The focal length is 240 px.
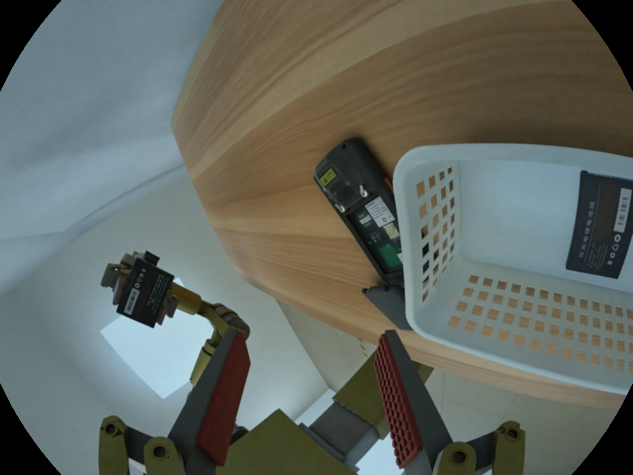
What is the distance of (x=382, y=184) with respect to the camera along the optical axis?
19.8 centimetres

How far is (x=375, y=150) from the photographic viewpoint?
0.665 ft

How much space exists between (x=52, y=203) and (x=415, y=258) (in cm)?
109.6

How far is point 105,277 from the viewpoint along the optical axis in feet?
0.756

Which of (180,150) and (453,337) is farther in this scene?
(180,150)

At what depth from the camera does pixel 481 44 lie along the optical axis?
3.64 inches

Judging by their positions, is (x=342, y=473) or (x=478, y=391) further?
(x=478, y=391)

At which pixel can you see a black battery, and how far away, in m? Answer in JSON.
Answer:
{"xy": [147, 287], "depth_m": 0.226}

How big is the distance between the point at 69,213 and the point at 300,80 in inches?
52.39

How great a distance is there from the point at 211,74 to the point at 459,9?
0.385 metres

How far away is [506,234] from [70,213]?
1551 mm

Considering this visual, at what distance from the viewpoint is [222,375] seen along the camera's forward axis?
0.239ft

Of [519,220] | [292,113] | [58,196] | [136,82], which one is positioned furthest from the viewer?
[58,196]

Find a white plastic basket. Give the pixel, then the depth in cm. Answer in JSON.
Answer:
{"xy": [532, 211], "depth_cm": 12.1}

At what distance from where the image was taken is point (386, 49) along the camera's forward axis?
0.460 ft

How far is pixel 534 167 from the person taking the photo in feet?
0.355

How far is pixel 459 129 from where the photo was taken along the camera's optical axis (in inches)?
5.48

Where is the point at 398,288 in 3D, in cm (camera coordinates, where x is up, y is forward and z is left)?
(-5.2, 23.3, -8.4)

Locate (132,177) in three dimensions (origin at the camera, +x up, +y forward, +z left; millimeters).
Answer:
(323, 1006, 998)
